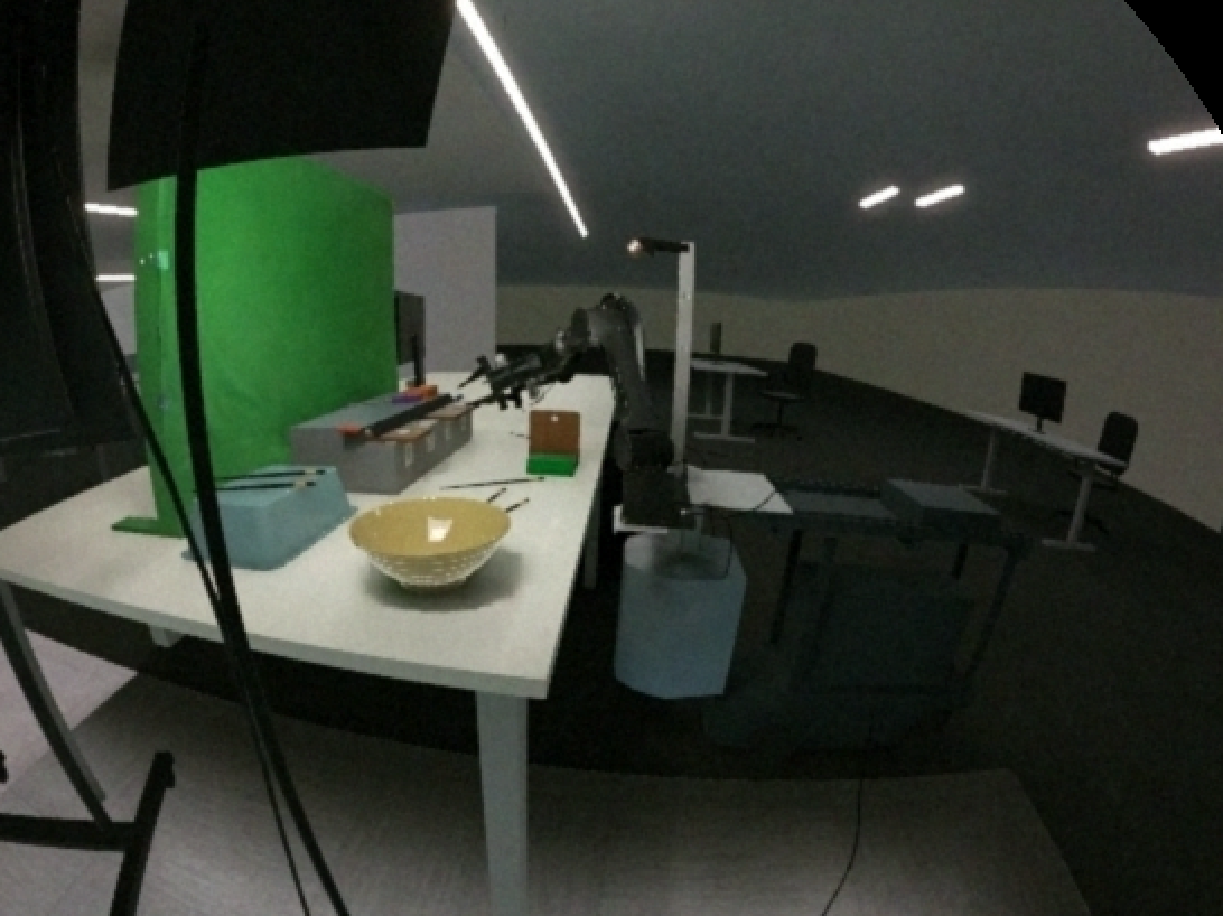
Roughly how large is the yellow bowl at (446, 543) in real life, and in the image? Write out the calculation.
True span ≈ 17.8 cm
Edge pixels: (356, 545), (499, 545)
Apparent span = 499 - 356 = 143 px
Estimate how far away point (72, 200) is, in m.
0.41
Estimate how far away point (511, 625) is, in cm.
64.8
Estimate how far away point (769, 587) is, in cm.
235.6
